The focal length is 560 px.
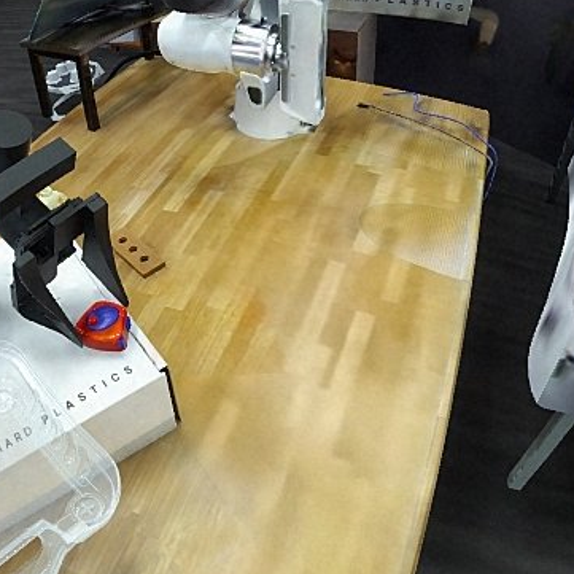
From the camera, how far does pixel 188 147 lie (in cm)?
105.7

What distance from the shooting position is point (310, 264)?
2.698 feet

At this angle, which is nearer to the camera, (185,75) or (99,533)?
(99,533)

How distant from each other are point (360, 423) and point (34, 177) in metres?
0.44

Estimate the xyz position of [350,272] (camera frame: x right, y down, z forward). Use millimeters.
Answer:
(93, -21, 812)

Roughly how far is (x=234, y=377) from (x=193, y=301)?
5.66 inches

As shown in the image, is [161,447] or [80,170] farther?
[80,170]

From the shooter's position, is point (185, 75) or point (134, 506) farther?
point (185, 75)

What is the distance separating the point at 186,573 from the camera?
0.50 meters

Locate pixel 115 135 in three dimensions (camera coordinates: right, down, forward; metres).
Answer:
(-0.353, -0.316, 1.094)

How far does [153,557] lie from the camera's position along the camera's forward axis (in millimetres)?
511

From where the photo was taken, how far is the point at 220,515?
0.55 metres

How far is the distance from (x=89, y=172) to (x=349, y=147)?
49.8 centimetres

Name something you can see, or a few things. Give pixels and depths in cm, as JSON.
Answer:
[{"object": "dark brown stand", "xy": [93, 31], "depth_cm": 103.6}]

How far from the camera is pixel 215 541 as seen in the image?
0.53m

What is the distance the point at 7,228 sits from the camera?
19.98 inches

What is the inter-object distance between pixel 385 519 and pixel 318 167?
65.5 centimetres

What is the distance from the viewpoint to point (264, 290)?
0.78m
